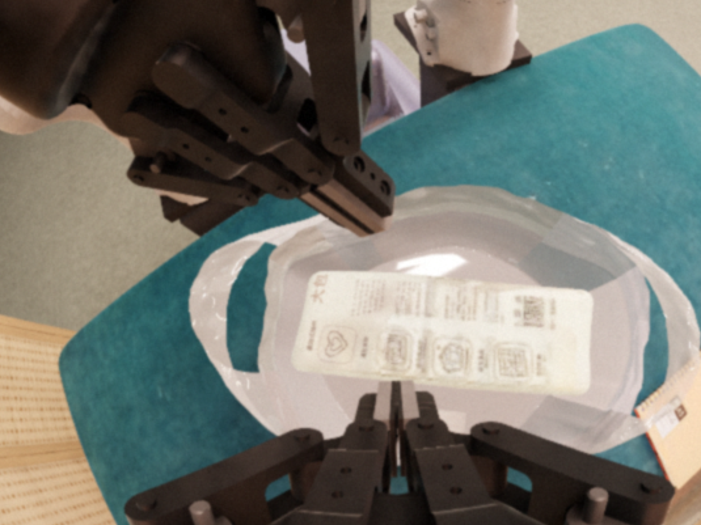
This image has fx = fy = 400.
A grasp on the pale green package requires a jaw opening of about 9.8 cm.
